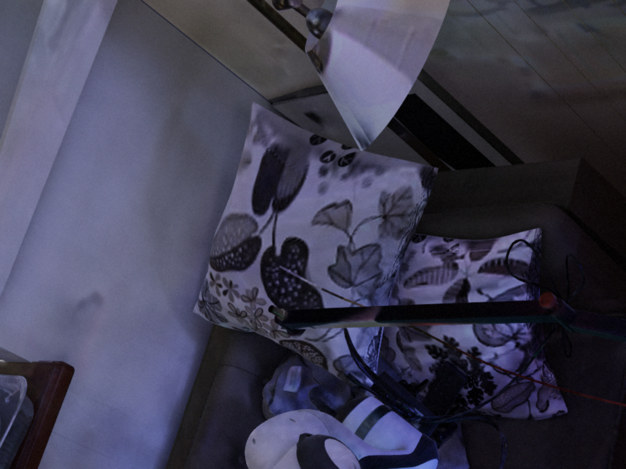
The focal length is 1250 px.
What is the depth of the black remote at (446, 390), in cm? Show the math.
Actual span ≈ 5.3 cm
Endpoints: (433, 382), (457, 396)
Apparent span = √((457 - 433)² + (396 - 382)²) = 28 px
Depth = focal length × actual span / apparent span = 1250 × 5.3 / 28 = 236.6 cm
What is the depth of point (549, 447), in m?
2.22
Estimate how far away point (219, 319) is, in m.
2.46
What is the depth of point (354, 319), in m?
1.84
